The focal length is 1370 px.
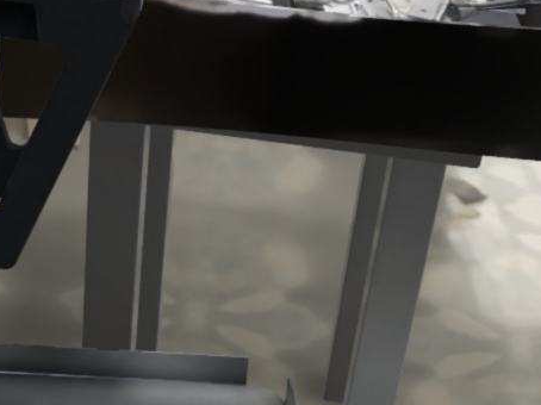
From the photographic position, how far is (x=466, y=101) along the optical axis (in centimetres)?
93.3

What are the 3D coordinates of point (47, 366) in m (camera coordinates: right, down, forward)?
(-0.066, 0.048, 0.407)

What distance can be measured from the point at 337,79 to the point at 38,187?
23.56 inches

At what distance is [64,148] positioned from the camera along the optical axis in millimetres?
325

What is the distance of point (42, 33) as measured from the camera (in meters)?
0.307

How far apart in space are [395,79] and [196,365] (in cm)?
53.5

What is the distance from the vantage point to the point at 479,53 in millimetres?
911

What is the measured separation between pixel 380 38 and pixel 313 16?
0.157 ft

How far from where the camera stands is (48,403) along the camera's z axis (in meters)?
0.391

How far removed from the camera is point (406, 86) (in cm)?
92.2

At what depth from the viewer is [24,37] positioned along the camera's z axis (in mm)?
314

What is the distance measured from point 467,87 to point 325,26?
0.361ft

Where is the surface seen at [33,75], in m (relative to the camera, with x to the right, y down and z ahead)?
(-0.155, -0.083, 0.908)

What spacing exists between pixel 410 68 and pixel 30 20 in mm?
622

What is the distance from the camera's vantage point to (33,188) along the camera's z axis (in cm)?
33.0

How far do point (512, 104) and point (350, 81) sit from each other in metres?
0.115

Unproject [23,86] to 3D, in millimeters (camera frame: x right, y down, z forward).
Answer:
(-162, -76, 912)

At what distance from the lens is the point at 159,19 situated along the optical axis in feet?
2.904
